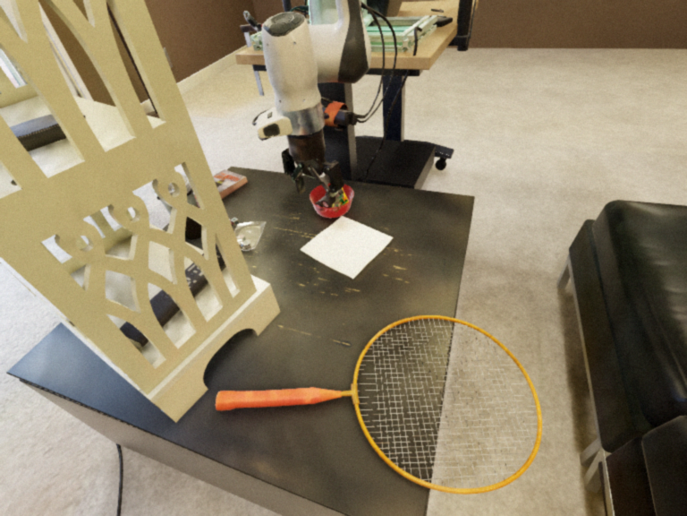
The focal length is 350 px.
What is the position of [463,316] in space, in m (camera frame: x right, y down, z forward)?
(0.403, 0.196, 1.166)

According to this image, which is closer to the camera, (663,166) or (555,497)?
(555,497)

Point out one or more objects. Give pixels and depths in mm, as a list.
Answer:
- white paper [351, 252]: 837 mm
- orange badminton racket [250, 399]: 563 mm
- small clear bag [242, 234]: 892 mm

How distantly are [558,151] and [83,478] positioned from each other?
2377 millimetres

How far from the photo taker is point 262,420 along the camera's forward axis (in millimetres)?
568

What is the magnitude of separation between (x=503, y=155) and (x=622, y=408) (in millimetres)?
1529

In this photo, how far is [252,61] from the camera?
3.509ft

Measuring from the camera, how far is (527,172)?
1.770 meters

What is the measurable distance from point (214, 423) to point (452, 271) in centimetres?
55.0

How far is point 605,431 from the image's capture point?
715mm

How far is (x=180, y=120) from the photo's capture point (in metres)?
0.418

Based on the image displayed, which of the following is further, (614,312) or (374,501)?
(614,312)

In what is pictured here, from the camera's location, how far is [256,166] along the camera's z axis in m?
2.001

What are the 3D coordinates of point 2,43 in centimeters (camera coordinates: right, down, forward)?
(-27.0, -17.0, 27.6)

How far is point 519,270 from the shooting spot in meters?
1.301

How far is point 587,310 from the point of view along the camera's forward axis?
2.990 feet

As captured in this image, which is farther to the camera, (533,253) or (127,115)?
(533,253)

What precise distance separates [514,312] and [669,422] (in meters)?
0.606
